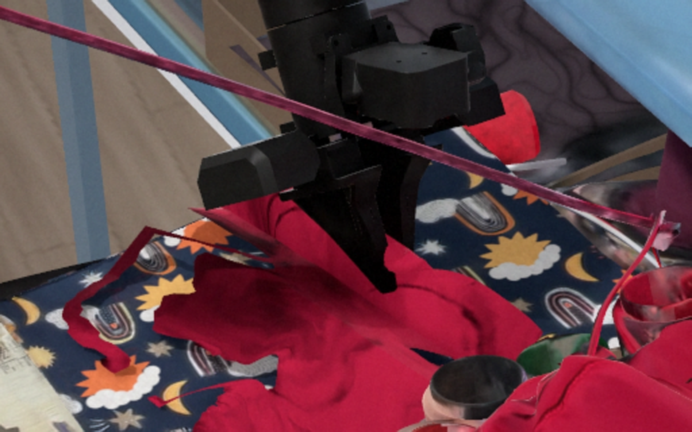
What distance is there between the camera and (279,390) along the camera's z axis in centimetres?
149.9

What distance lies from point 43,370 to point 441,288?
0.726 feet

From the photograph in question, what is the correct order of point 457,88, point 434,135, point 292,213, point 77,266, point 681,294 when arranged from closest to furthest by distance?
point 681,294
point 457,88
point 292,213
point 434,135
point 77,266

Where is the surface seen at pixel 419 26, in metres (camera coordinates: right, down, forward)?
(0.053, -0.136, 2.004)

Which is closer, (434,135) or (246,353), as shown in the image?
(246,353)

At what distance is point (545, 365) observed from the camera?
137.1 cm

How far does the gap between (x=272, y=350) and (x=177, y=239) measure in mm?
130

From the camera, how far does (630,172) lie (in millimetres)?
1863

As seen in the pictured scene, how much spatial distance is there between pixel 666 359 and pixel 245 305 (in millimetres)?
300

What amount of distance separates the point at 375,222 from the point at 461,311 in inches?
2.71

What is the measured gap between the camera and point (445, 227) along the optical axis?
1.612 metres

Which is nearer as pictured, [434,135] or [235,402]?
[235,402]

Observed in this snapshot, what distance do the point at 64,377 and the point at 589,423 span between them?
411 mm

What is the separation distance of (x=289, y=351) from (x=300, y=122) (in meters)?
0.125

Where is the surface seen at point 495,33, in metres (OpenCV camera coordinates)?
(0.106, -0.130, 1.995)

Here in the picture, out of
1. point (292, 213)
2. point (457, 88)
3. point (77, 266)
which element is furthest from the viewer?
point (77, 266)

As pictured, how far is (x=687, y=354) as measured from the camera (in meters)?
1.318

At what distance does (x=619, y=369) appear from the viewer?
1216 mm

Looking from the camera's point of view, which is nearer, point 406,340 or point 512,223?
point 406,340

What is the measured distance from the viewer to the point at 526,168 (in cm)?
183.2

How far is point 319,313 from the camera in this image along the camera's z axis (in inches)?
59.56

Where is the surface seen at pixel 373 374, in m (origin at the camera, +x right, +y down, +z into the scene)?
(0.015, 0.084, 1.482)

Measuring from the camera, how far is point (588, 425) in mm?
1203
